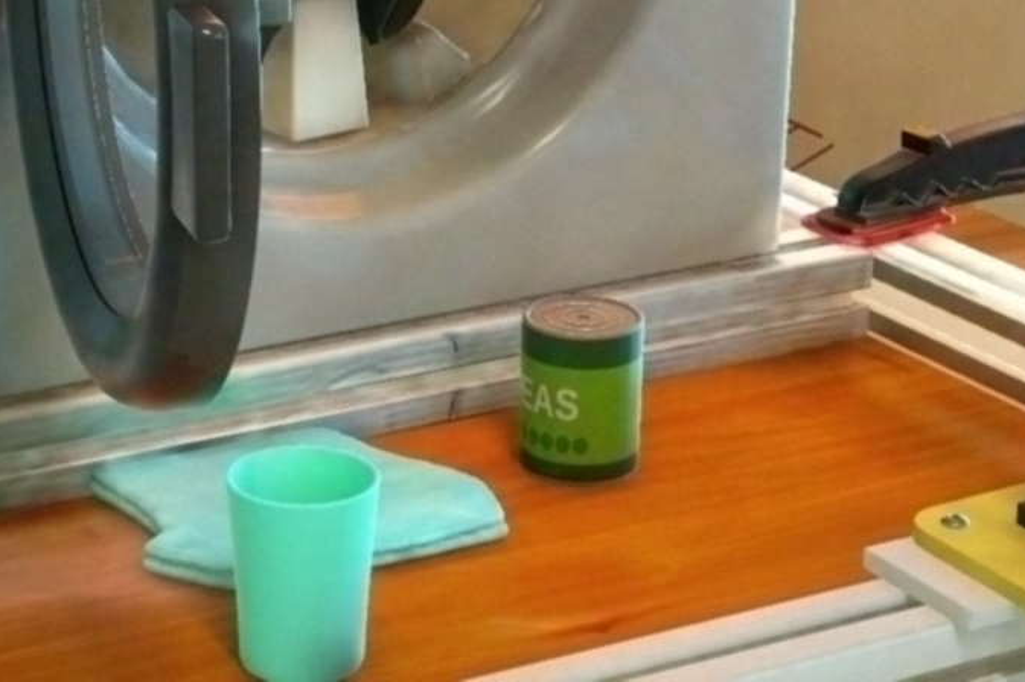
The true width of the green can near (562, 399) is 4.4 cm.
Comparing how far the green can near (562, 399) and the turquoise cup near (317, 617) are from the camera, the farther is the green can.
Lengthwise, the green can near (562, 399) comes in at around 7.3 cm.
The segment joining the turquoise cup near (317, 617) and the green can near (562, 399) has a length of 18.7 cm.
